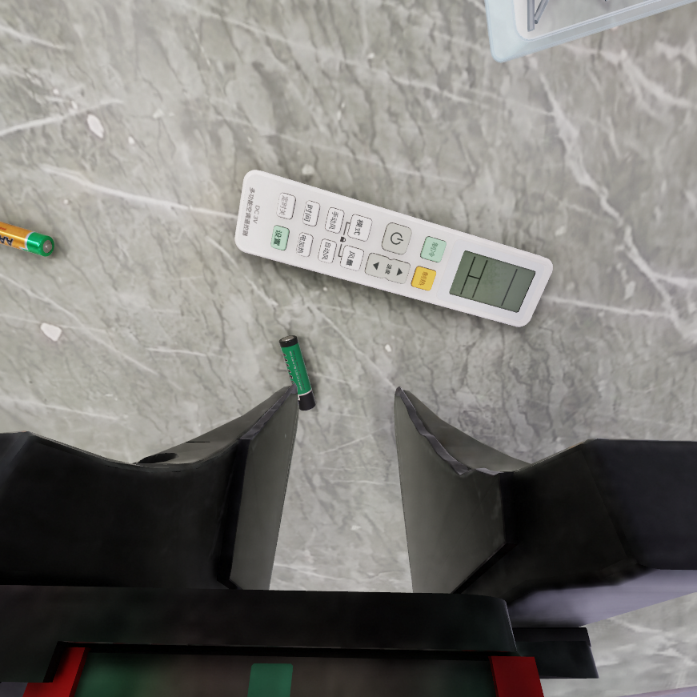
Distance, the white remote control at pixel (x=345, y=225) to the green battery at pixel (x=296, y=375), in centimeters? Digits only.
8.4
Distance, pixel (x=553, y=150) to pixel (x=146, y=6), in centimeters? Digits only.
18.7
Distance, pixel (x=171, y=132) to pixel (x=380, y=185), in centimeters? Digits only.
9.8
Distance, pixel (x=69, y=320) to pixel (x=565, y=349), in centimeters? Digits only.
27.6
Depth ordering question: the white remote control at pixel (x=345, y=225) in front of pixel (x=224, y=566) relative to the camera?
nope
Which is more close to camera, pixel (x=146, y=6) or pixel (x=69, y=320)?
pixel (x=146, y=6)
